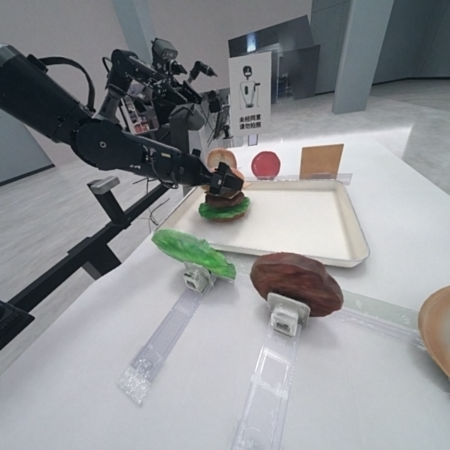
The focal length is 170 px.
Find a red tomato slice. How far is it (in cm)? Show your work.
Pixel: (268, 159)
Edges: (251, 163), (280, 163)
Span in the image = 280 - 251 = 29 px
True span: about 7.7 cm
Depth = focal length * true span / span in the image = 170 * 7.7 / 29 = 45.1 cm
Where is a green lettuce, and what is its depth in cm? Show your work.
Pixel: (202, 253)
Edges: (152, 236), (234, 265)
Span in the image = sqrt((234 - 152)^2 + (265 - 236)^2) = 87 px
True span: about 11.2 cm
Depth = focal length * true span / span in the image = 170 * 11.2 / 87 = 21.9 cm
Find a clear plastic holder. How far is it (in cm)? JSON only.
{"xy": [262, 422], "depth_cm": 14.4}
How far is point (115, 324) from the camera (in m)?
0.24
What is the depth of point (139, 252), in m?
0.35
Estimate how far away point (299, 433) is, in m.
0.14
